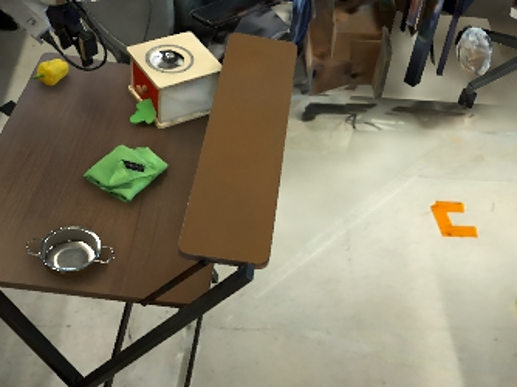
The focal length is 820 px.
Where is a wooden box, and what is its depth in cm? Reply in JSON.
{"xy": [184, 87], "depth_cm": 168.8}
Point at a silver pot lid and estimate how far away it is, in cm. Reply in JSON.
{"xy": [172, 61], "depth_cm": 170.2}
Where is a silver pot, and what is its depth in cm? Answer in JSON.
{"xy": [68, 243], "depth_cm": 144.7}
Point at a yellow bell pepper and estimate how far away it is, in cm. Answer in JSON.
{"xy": [56, 65], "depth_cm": 173.4}
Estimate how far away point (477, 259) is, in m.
2.57
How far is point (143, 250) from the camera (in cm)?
147.1
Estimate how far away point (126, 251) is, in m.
1.46
